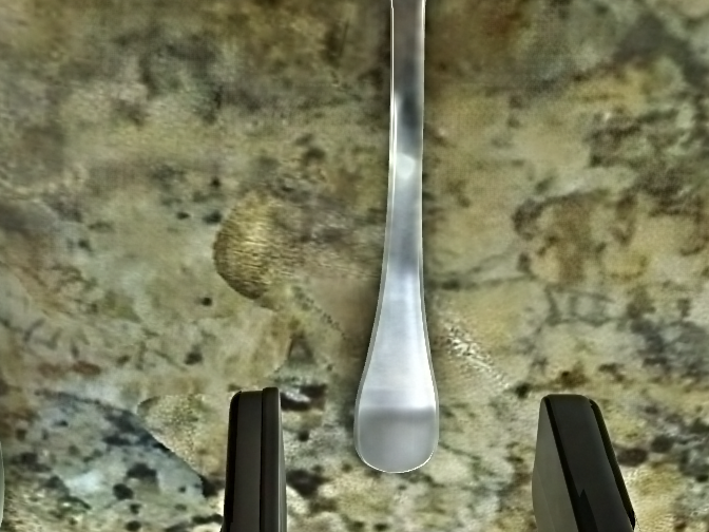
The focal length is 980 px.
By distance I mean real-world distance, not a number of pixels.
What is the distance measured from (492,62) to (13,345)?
0.124 metres

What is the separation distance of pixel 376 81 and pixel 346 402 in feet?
0.271

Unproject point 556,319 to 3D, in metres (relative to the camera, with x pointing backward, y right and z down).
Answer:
(-0.220, 0.045, 0.012)

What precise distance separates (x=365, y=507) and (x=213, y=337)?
0.217 ft

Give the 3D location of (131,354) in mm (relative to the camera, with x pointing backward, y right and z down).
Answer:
(-224, -51, 20)

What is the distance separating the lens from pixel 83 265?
0.210 meters

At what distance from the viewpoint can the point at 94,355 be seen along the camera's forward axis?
22.4 centimetres

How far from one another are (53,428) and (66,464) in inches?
0.50

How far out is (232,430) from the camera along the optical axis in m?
0.122

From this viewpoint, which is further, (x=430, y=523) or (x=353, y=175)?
(x=430, y=523)

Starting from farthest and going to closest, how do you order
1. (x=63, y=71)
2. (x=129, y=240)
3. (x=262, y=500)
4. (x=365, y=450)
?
1. (x=365, y=450)
2. (x=129, y=240)
3. (x=63, y=71)
4. (x=262, y=500)

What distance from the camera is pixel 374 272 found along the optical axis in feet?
0.694

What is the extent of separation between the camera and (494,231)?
0.676 feet

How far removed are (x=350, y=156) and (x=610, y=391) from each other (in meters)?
0.088

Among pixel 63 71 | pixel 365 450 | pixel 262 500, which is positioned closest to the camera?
pixel 262 500

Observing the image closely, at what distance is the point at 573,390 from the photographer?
23.2cm

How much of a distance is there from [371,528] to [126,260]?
101mm

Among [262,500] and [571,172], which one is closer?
[262,500]

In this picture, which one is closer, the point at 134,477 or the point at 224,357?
the point at 224,357

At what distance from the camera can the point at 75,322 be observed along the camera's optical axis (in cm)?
21.8

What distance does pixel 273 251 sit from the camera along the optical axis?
0.683ft

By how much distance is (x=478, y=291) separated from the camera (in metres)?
0.215

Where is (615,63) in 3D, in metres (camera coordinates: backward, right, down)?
(-0.185, 0.049, -0.038)
